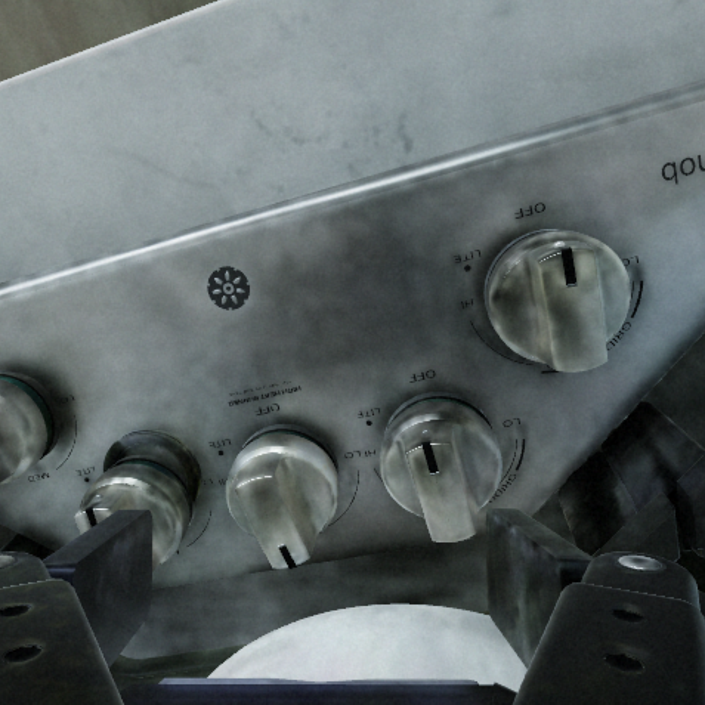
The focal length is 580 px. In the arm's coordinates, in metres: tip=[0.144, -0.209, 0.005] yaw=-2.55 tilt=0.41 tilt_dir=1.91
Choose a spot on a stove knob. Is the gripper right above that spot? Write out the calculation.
Stove knob: pixel (294, 475)
Going straight down, the gripper lands at: (347, 367)
Error right in the image: about -0.017 m
Error up in the image: about -0.032 m
Image right, in the arm's axes = (cos(yaw), sin(yaw)) = (cos(-2.55), sin(-2.55)) = (-0.830, -0.558)
Image up, in the arm's axes = (-sin(yaw), cos(yaw)) = (0.558, -0.830)
Move = error right * image right + error up * image up = -0.017 * (-0.830, -0.558) + (-0.032) * (0.558, -0.830) = (-0.004, 0.036) m
New position = tip + move = (0.144, -0.209) + (-0.004, 0.036) = (0.140, -0.173) m
Length of the move = sqrt((-0.004)^2 + 0.036^2) = 0.036 m
Lined up (within 0.02 m)? 0.036 >= 0.02, so no
